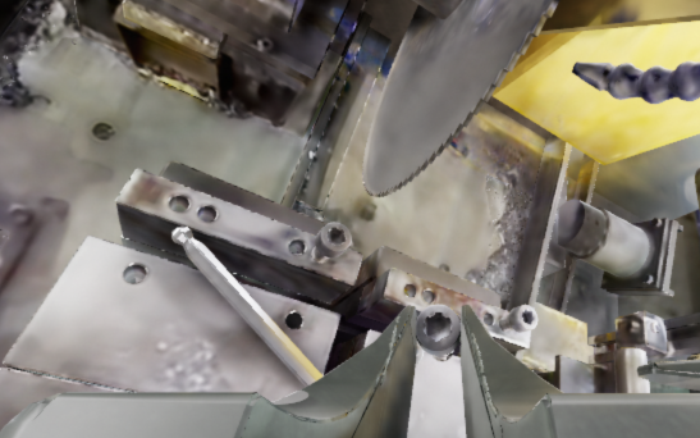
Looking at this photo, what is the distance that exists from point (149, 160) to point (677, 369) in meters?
0.60

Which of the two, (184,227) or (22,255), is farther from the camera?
(22,255)

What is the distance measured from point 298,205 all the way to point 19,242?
0.941 ft

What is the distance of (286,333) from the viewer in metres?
0.22

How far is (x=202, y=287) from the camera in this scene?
0.22 m

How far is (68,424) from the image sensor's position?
39 mm

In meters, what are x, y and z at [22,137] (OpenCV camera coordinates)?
(-0.335, -0.086, 0.579)

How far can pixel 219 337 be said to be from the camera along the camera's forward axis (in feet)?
0.70

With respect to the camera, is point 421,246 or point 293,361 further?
point 421,246

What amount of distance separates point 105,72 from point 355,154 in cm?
30.8

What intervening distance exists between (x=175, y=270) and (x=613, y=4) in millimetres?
238

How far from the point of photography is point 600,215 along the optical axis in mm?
780

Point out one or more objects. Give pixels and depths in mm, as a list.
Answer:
- socket bolt (431,337): 144 mm

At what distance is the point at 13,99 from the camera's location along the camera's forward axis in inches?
23.00

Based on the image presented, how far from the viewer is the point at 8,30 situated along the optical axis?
1.953ft

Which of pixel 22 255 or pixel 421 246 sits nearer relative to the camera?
pixel 22 255

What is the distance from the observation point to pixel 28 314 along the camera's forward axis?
0.55 m

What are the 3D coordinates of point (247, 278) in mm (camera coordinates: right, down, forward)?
(-52, 36, 275)
